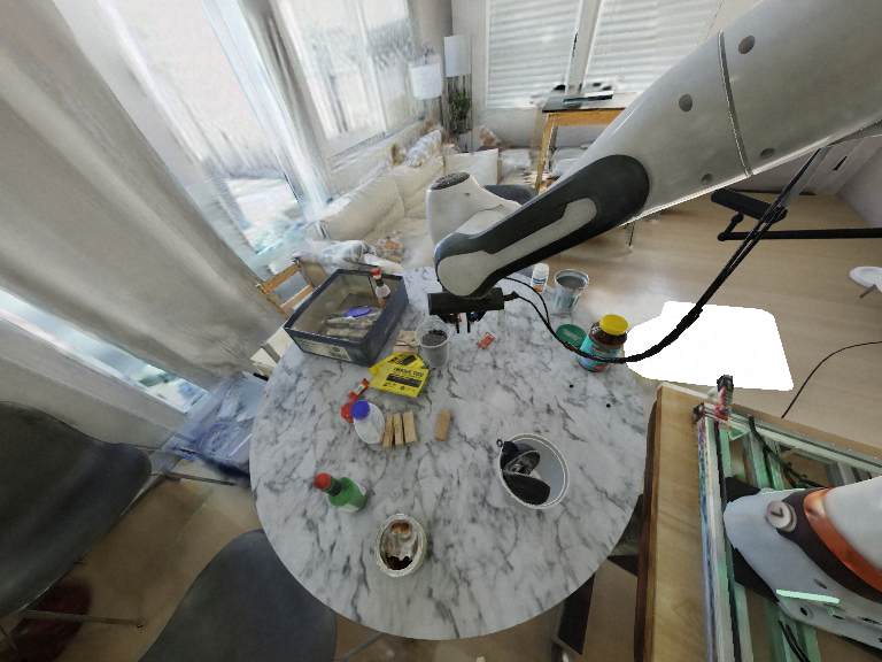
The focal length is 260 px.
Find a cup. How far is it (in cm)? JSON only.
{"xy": [434, 348], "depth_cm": 67.6}
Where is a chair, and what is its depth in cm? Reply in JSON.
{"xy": [77, 499], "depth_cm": 91.8}
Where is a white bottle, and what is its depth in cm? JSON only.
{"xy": [368, 431], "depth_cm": 56.8}
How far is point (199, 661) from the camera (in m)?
0.641
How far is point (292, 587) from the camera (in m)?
0.702
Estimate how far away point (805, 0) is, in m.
0.149
